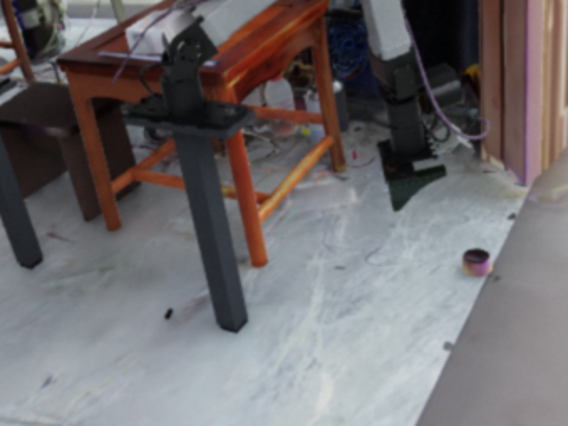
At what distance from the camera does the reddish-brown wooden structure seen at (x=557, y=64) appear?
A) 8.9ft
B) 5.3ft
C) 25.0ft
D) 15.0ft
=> B
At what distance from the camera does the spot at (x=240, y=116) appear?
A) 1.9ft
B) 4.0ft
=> B
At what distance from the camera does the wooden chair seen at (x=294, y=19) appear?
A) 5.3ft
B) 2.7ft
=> A
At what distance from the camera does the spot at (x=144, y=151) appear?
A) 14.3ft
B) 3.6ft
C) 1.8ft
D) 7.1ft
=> D
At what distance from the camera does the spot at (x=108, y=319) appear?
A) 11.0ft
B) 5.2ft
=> B
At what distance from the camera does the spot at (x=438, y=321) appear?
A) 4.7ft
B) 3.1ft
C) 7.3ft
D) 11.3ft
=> A
